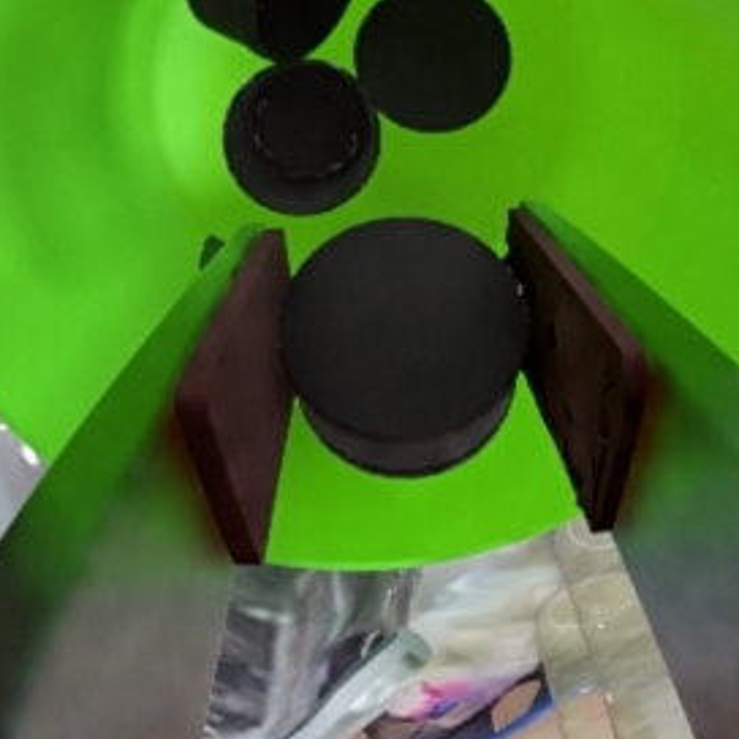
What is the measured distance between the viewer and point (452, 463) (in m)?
0.08

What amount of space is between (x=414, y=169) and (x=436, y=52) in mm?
37

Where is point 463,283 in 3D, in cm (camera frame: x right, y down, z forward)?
(1.2, -1.1, 7.0)

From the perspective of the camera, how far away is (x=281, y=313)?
71mm

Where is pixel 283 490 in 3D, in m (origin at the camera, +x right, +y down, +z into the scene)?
(-0.014, 0.021, 0.094)

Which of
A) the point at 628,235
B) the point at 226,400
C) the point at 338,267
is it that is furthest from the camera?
the point at 628,235

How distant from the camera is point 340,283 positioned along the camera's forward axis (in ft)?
0.23

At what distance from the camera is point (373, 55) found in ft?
0.32

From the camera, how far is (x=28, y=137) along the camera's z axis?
77 mm

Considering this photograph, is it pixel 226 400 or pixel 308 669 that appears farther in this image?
pixel 308 669

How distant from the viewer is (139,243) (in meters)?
0.11

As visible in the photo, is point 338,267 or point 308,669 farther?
point 308,669

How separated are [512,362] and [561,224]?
19 mm

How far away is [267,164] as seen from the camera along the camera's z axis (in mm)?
127

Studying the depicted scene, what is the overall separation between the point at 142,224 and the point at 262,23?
51 mm

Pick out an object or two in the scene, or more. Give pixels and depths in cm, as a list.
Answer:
- black cap [446,77]: 10.0 cm

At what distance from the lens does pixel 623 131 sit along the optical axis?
3.91 inches

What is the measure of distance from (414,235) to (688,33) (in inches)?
2.23
